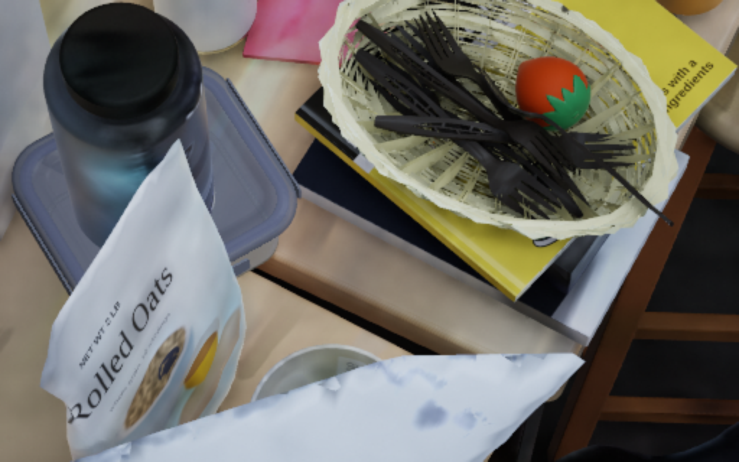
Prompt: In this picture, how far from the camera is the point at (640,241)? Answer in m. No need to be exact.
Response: 1.5

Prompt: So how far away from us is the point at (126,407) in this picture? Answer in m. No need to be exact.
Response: 1.4

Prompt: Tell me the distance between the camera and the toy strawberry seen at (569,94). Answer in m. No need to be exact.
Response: 1.5

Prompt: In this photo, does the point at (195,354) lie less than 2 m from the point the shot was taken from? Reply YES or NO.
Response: YES.

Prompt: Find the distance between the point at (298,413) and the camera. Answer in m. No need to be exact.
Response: 1.3

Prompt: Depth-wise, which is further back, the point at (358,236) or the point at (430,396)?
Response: point at (358,236)

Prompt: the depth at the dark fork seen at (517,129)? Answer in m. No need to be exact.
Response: 1.5

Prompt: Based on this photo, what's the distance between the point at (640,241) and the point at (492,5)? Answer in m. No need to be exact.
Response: 0.2

